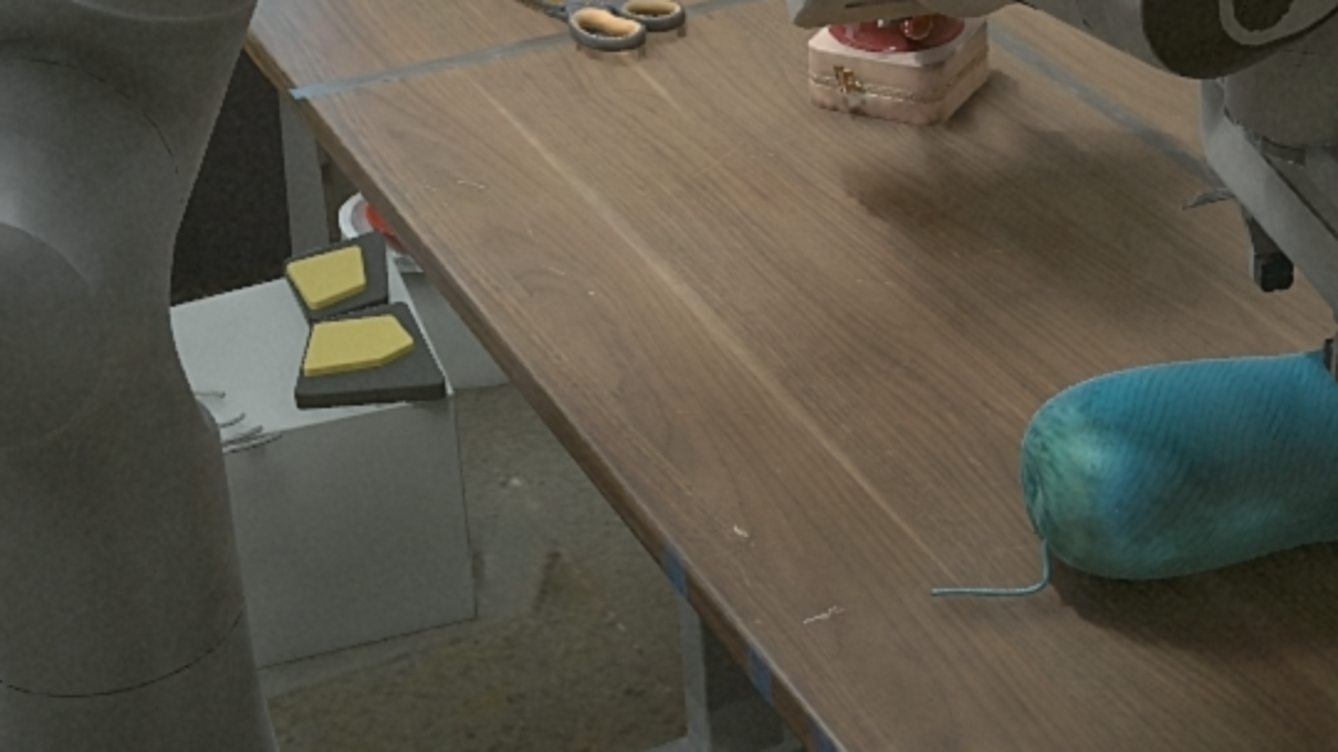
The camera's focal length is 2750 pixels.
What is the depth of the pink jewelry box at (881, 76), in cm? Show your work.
Physical size ≈ 12.6 cm
Opposite edges: (808, 82), (988, 68)
Size in pixels = √((988 - 808)² + (82 - 68)²) = 181 px
Distance from the camera = focal length · physical size / size in pixels = 2750 · 12.6 / 181 = 191.4 cm
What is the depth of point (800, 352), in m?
1.571
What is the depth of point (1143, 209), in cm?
171.5
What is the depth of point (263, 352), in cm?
280.1
